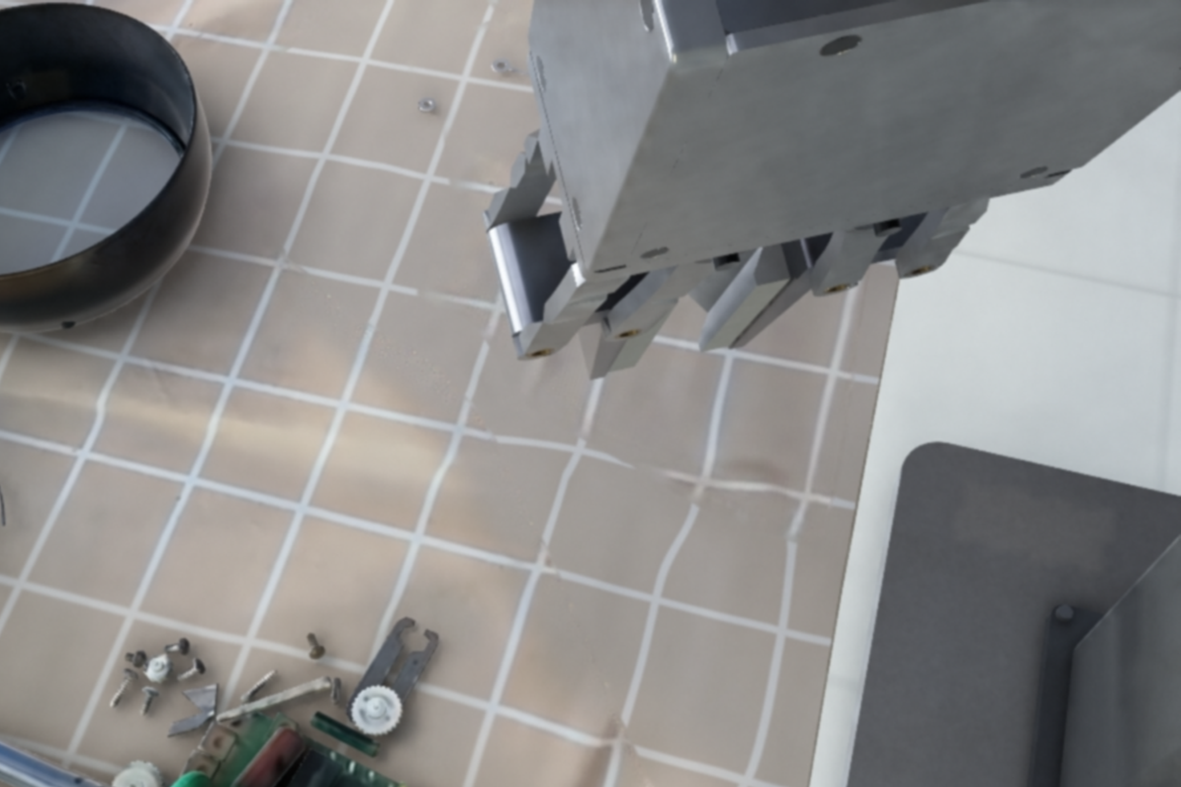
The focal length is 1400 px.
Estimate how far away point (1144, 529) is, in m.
1.000
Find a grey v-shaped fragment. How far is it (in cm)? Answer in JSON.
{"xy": [206, 703], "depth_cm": 45.0}
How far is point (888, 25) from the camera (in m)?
0.144
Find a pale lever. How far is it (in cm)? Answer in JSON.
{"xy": [303, 690], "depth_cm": 44.9}
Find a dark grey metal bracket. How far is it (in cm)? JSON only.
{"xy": [369, 678], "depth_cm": 45.2}
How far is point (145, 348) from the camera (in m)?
0.523
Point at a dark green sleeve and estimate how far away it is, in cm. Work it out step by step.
Pixel: (355, 739)
Opposite edges: (311, 716), (379, 752)
Size in pixels = √((379 - 311)² + (752 - 716)²) = 77 px
Physical size ≈ 2.5 cm
Depth = focal length × physical size / size in pixels = 1400 × 2.5 / 77 = 45.5 cm
